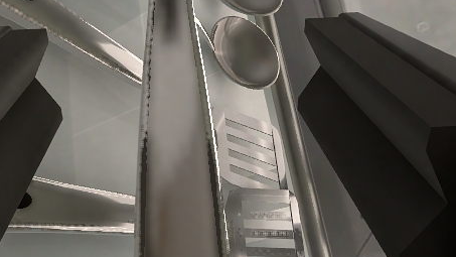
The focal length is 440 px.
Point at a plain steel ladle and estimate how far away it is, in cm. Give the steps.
Position in the image: (239, 52)
Endpoints: (225, 17), (263, 88)
Size in pixels = sqrt((263 - 225)^2 + (88 - 17)^2) = 81 px
Actual size: about 7.8 cm
Depth = focal length * actual size / size in pixels = 440 * 7.8 / 81 = 42.4 cm
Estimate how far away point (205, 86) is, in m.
0.114
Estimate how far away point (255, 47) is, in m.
0.445
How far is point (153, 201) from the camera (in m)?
0.100
